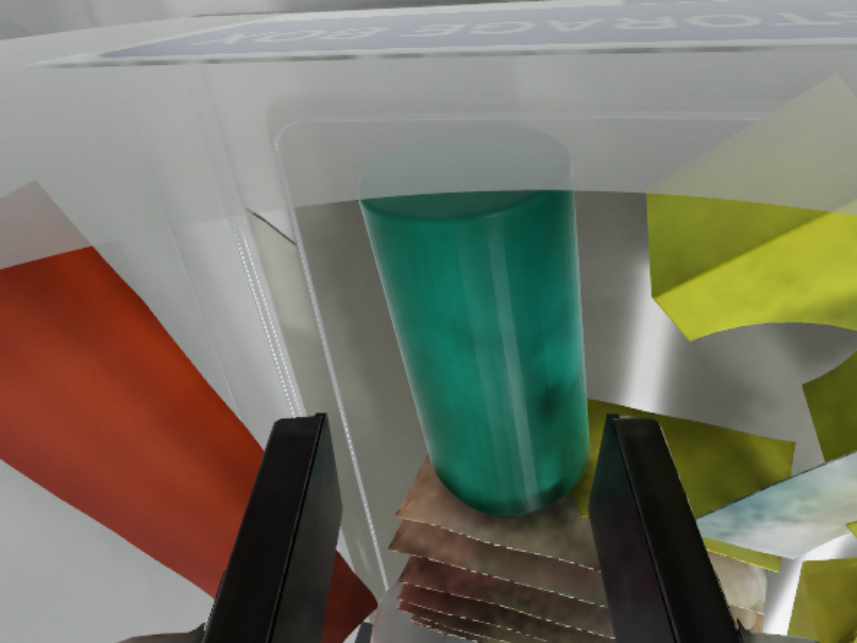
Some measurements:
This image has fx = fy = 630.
Question: Looking at the image, does the surface at 543,313 sit to the right of the end effector?
Answer: yep

Question: How far is the fingertip position from the green cylindrical block at 453,300?
Answer: 2.3 cm

